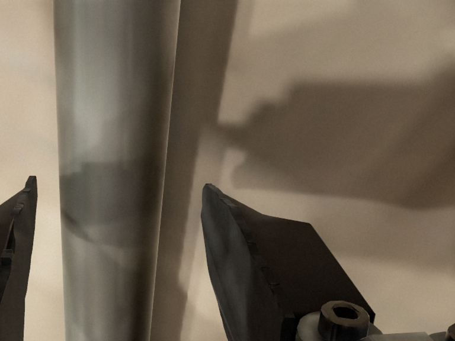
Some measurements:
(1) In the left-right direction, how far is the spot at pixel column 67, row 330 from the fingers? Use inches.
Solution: left 0.5
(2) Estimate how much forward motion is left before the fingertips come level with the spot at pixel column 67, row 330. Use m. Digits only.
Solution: 0.007
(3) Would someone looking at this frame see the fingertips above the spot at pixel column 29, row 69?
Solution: no
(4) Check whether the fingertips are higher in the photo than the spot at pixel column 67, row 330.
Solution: yes
